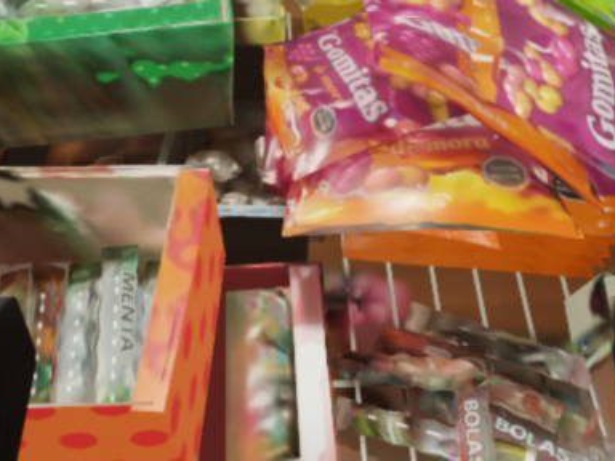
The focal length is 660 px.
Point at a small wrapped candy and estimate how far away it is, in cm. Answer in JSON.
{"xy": [388, 423], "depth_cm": 33.9}
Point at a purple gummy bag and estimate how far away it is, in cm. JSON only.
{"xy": [609, 130], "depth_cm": 30.3}
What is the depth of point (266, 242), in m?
0.36
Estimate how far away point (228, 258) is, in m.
0.38
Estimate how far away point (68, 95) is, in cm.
33.2
